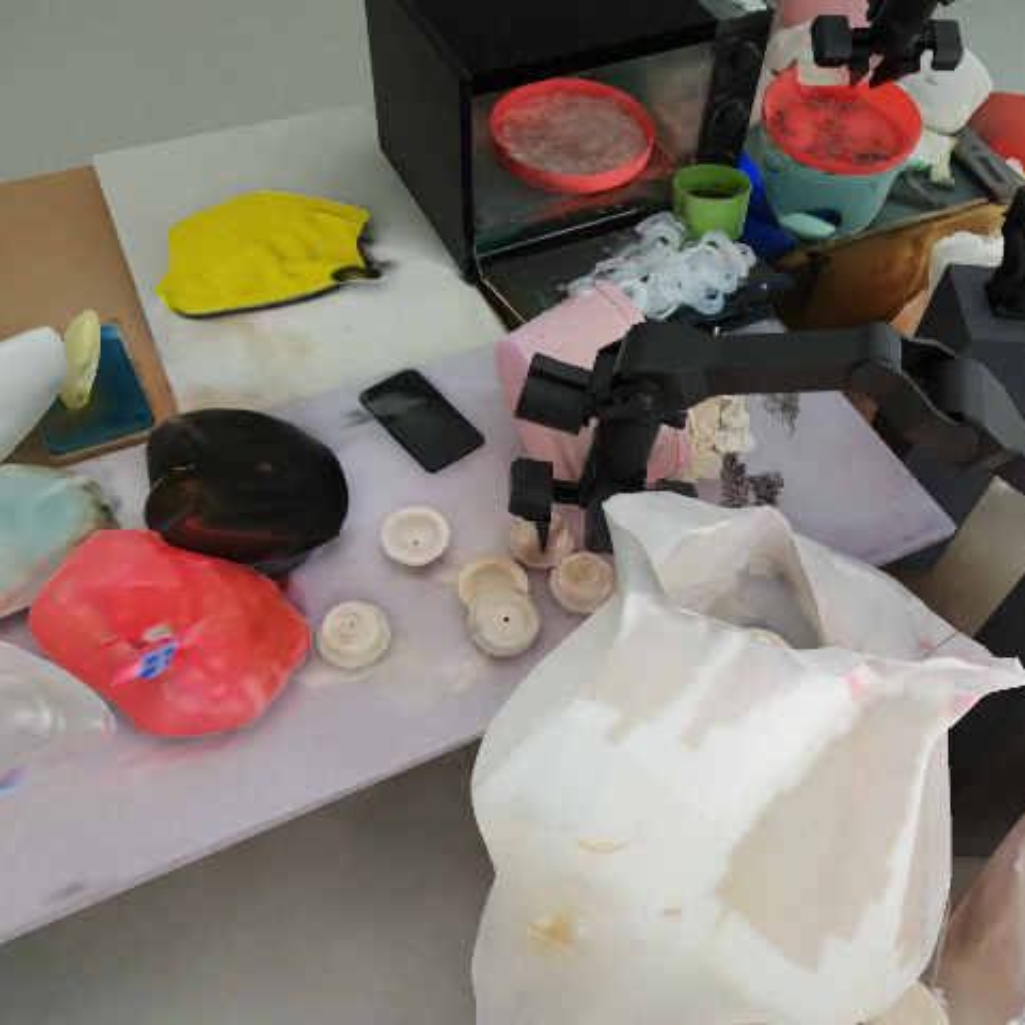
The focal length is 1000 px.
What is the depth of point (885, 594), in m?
0.966
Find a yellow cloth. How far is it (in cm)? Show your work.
Position in the image: (276, 253)
Opposite edges: (171, 265), (362, 226)
Size in the image = sqrt((362 - 171)**2 + (265 - 226)**2) = 195 px
True size ~ 25.3 cm
Depth = focal length * true size / size in the image = 1000 * 25.3 / 195 = 129.7 cm
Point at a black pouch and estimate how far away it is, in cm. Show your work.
Position in the image: (267, 483)
Opposite edges: (149, 483), (347, 490)
Size in the image = sqrt((347 - 149)**2 + (490 - 483)**2) = 198 px
True size ~ 21.3 cm
Depth = focal length * true size / size in the image = 1000 * 21.3 / 198 = 107.6 cm
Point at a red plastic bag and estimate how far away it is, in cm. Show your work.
Position in the image: (197, 641)
Opposite edges: (112, 700), (223, 559)
Size in the image = sqrt((223 - 112)**2 + (700 - 559)**2) = 179 px
True size ~ 16.5 cm
Depth = focal length * true size / size in the image = 1000 * 16.5 / 179 = 92.2 cm
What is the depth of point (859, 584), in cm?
96.3
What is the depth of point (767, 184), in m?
1.457
